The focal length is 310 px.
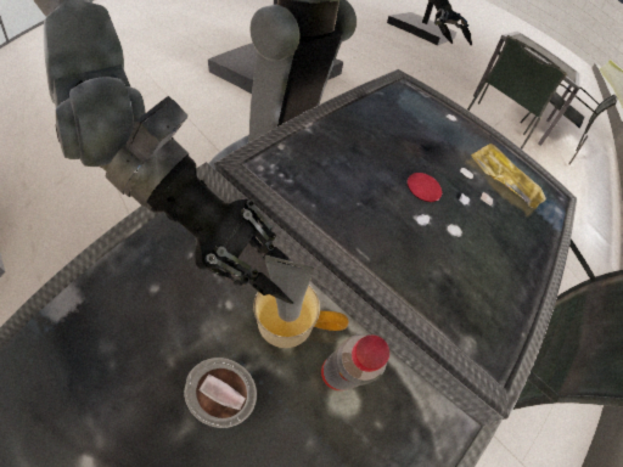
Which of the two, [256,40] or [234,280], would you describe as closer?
[234,280]

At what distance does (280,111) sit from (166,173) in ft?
2.111

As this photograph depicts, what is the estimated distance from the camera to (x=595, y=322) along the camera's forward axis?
1.926ft

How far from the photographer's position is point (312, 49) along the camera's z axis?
665 mm

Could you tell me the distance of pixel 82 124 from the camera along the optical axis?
0.692 ft

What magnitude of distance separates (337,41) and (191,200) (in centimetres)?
66.5

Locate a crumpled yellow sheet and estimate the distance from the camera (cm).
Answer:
(516, 181), 73.2 cm

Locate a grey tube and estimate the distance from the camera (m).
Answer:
[288,282], 0.334 m

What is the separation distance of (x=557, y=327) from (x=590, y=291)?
164 mm

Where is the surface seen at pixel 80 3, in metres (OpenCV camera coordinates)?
(-0.317, -0.317, 0.250)

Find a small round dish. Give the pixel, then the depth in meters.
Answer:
[202,406], 0.382 meters

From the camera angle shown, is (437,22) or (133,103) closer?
(133,103)

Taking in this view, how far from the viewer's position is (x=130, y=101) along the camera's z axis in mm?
250

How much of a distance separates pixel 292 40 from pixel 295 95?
0.681 ft

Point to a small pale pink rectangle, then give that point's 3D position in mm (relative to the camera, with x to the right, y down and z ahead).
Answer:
[212,387], at (-146, 227, 398)

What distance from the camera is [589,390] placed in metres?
0.432

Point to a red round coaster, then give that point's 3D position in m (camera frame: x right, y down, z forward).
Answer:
(422,181), at (0.267, -0.124, 0.697)

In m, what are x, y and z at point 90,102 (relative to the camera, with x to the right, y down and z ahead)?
(-0.201, -0.119, 0.211)

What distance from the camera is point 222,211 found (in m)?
0.307

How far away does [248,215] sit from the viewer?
12.88 inches

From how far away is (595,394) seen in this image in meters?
0.409
